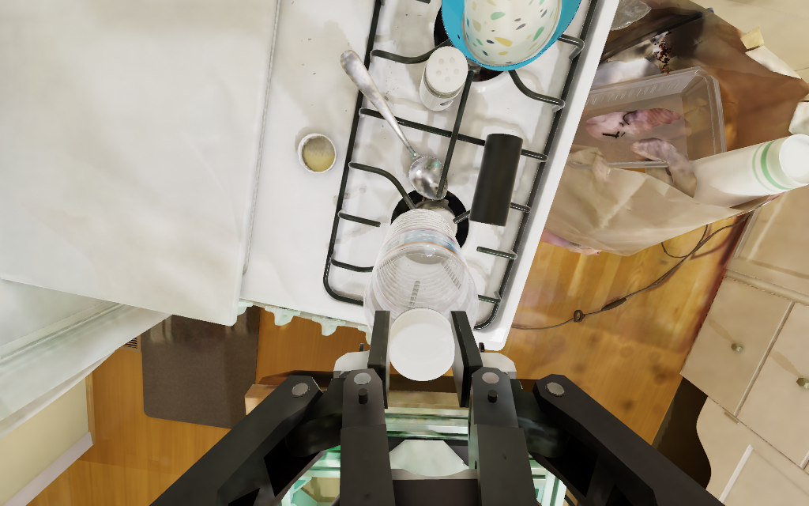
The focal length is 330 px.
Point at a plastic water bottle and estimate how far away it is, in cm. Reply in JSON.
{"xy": [412, 277], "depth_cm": 15.7}
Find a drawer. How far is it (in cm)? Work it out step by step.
Pixel: (709, 364)
Endpoints: (707, 394), (760, 288)
Apparent span = √((760 − 707)² + (394 − 288)²) = 119 px
Real span ≈ 47.0 cm
Depth = focal length × real span / apparent span = 330 × 47.0 / 119 = 130.3 cm
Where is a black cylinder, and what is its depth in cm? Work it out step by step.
Pixel: (502, 186)
Endpoints: (487, 223), (505, 133)
Apparent span = √((505 − 487)² + (223 − 133)²) = 92 px
Real span ≈ 9.0 cm
Depth = focal length × real span / apparent span = 330 × 9.0 / 92 = 32.3 cm
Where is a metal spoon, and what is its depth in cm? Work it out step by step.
Pixel: (351, 62)
Endpoints: (344, 52), (415, 158)
Apparent span = √((415 − 344)² + (158 − 52)²) = 128 px
Real span ≈ 12.7 cm
Depth = focal length × real span / apparent span = 330 × 12.7 / 128 = 32.7 cm
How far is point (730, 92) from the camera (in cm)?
50.5
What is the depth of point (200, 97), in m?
0.361
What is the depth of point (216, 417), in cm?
158.1
